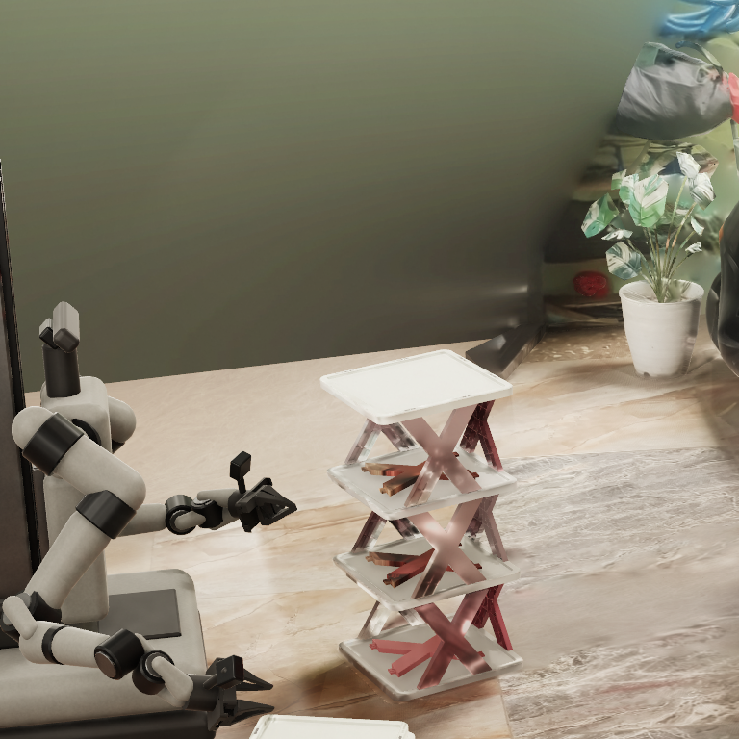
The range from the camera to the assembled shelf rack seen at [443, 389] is 13 feet.
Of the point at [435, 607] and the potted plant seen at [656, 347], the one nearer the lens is the point at [435, 607].
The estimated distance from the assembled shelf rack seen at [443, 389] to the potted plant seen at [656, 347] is 6 feet.
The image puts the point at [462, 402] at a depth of 13 feet.
